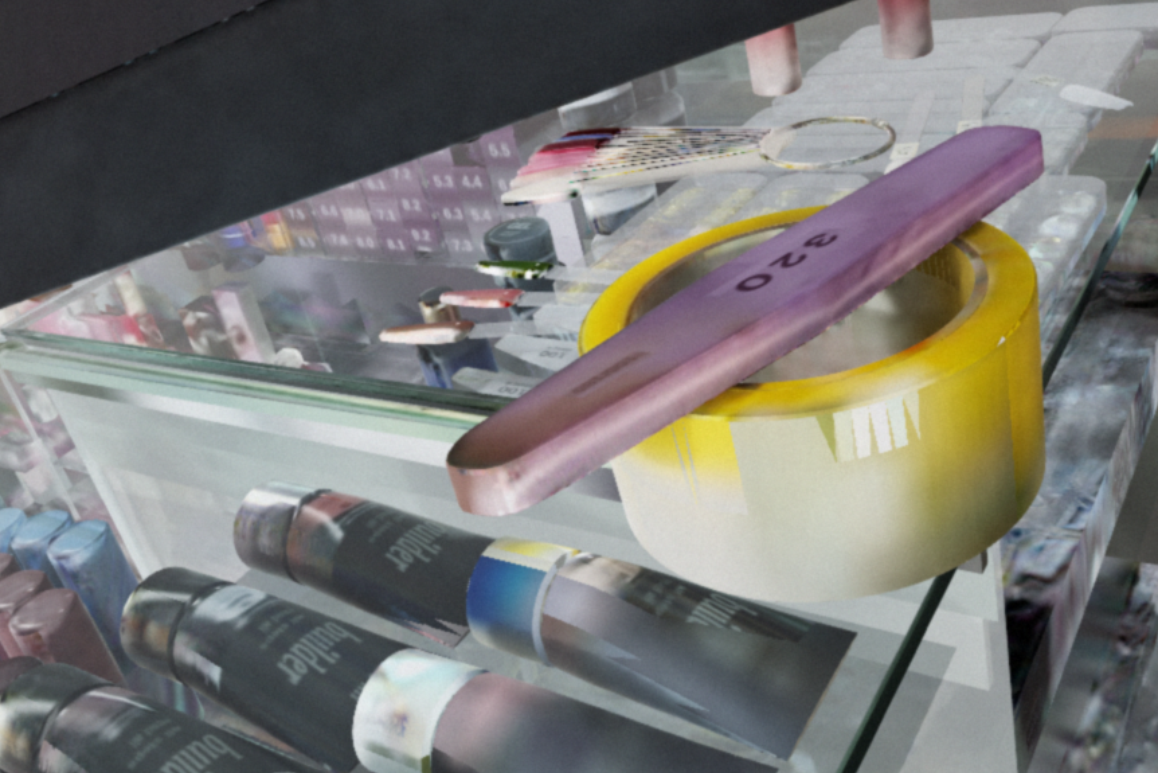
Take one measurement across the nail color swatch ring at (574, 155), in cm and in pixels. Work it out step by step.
Physical size ~ 16.6 cm
Opposite edges: (517, 172), (891, 126)
Apparent size = sqrt((891 - 517)**2 + (172 - 126)**2) = 377 px
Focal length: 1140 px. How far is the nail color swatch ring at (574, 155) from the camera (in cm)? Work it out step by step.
Depth = focal length * physical size / apparent size = 1140 * 16.6 / 377 = 50.2 cm
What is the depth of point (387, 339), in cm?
41.5
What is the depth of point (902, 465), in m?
0.230
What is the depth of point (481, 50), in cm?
12.2
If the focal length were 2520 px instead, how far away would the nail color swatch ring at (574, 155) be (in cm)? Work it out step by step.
Depth = focal length * physical size / apparent size = 2520 * 16.6 / 377 = 111.0 cm
